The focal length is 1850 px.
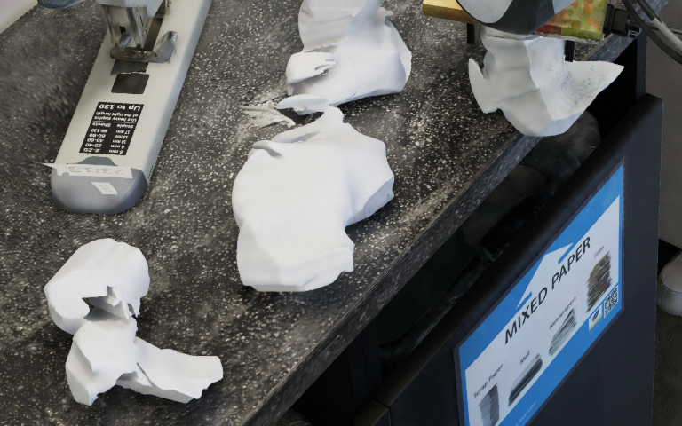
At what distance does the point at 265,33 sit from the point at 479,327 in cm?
33.1

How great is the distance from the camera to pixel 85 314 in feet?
4.49

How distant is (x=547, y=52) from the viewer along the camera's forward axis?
1.50 m

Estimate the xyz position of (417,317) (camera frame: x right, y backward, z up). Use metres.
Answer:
(0.090, -2.165, -0.122)

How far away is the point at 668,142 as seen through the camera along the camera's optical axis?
240.9 centimetres

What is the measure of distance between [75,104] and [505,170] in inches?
15.25

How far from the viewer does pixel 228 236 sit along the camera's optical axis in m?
1.51

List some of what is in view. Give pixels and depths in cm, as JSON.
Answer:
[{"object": "grey heavy-duty stapler", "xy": [109, 151], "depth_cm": 156.3}, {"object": "white crumpled paper", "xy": [529, 85], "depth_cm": 149.3}, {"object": "mixed paper bin door", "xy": [509, 362], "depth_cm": 177.0}]

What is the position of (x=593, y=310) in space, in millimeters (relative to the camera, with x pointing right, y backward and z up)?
(259, -1898, -100)

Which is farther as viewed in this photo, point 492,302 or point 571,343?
point 571,343

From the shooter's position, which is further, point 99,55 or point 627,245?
point 627,245

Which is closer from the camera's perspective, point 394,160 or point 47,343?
point 47,343

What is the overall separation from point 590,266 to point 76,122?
0.55m

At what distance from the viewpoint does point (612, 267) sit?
189.4cm

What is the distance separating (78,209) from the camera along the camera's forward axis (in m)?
1.54

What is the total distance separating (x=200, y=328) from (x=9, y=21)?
437 mm

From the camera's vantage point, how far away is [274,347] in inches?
56.19

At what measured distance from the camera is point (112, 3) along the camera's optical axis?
1551mm
